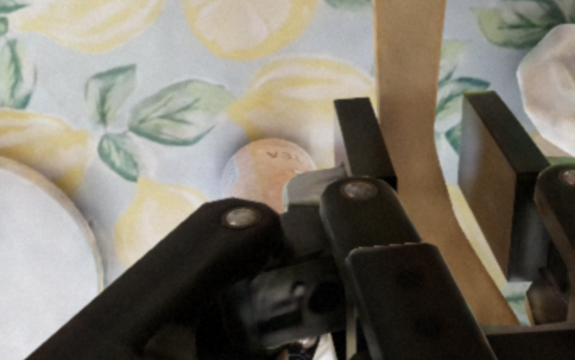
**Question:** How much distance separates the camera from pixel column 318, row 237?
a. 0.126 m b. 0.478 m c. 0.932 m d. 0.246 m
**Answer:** a. 0.126 m

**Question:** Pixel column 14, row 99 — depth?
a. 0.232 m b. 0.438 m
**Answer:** b. 0.438 m

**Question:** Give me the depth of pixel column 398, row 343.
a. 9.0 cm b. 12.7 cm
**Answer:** a. 9.0 cm

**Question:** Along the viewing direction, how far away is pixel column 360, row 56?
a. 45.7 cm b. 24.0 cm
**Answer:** a. 45.7 cm

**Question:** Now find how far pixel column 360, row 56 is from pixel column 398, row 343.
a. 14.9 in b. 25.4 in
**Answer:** a. 14.9 in

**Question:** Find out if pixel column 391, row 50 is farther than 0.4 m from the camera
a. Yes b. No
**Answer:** b. No

